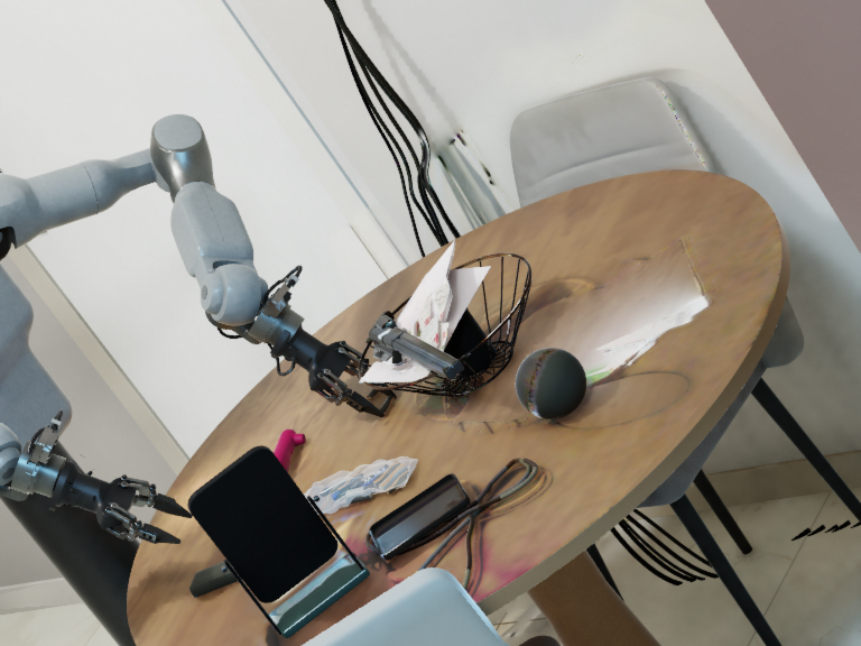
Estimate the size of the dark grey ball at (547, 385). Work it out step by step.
Physical span ≈ 10.1 cm
Edges: (525, 408), (576, 358)
Span in the image = sqrt((576 - 525)^2 + (408 - 358)^2) = 71 px
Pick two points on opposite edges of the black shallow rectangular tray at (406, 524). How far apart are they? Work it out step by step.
Physical span ≈ 14.8 cm
Edges: (375, 546), (462, 487)
Span in the image = sqrt((462 - 375)^2 + (546 - 487)^2) = 105 px
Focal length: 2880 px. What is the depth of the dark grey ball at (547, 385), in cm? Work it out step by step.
Depth = focal length * physical span / span in the image = 2880 * 10.1 / 71 = 409.7 cm
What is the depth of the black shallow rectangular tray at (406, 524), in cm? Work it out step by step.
Depth = focal length * physical span / span in the image = 2880 * 14.8 / 105 = 405.9 cm
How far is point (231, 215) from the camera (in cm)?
452.6
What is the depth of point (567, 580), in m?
4.393
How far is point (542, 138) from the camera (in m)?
4.790
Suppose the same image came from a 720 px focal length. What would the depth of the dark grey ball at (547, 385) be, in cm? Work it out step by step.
Depth = focal length * physical span / span in the image = 720 * 10.1 / 71 = 102.4 cm
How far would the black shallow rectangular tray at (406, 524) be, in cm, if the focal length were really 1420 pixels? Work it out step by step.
Depth = focal length * physical span / span in the image = 1420 * 14.8 / 105 = 200.2 cm
